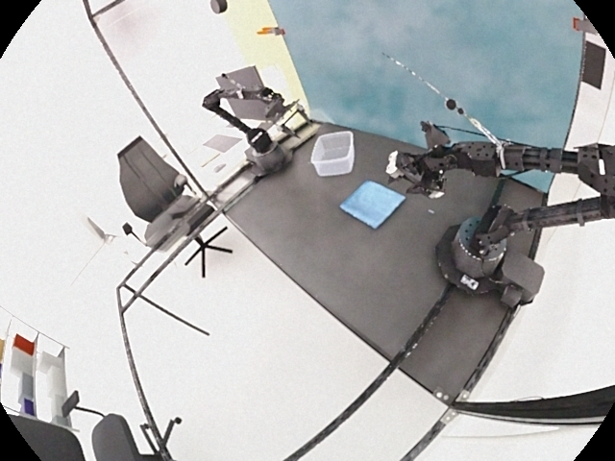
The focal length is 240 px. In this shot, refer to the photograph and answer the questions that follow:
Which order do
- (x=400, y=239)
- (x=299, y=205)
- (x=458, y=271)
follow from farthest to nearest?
(x=299, y=205) → (x=400, y=239) → (x=458, y=271)

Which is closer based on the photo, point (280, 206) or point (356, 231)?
point (356, 231)

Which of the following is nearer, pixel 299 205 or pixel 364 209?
pixel 364 209

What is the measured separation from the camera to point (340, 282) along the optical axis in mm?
619

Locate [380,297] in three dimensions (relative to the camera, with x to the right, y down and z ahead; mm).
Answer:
(177, 163, 558)

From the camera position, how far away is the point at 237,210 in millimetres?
960

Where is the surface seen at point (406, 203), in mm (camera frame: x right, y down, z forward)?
(310, -85, 711)

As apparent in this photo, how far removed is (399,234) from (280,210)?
430 millimetres

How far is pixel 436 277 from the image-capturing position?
536 millimetres

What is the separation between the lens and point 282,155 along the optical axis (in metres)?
1.05

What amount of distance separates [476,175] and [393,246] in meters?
0.34

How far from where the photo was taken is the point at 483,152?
0.31 meters

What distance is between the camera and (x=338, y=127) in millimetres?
1137

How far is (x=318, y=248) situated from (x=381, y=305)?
0.26 m

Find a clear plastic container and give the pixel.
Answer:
(333,151)

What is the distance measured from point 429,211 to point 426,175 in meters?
0.22

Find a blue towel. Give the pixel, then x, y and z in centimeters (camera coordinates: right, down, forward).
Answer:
(366, 207), at (18.5, -7.1, 74.1)

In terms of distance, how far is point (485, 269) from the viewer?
440 mm

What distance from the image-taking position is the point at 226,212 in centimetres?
98.0
